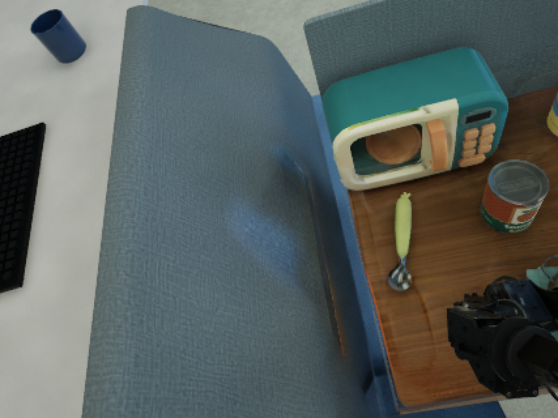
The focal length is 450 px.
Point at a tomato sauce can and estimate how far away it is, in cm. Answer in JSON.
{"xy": [520, 180], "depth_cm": 56.1}
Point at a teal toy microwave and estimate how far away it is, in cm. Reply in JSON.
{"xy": [452, 115], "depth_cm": 56.5}
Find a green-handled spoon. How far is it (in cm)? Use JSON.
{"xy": [401, 230], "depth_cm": 63.1}
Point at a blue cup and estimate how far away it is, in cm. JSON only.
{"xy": [65, 34], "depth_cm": 99.1}
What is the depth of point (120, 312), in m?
0.514
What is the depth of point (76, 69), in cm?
102.3
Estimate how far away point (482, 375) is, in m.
0.367
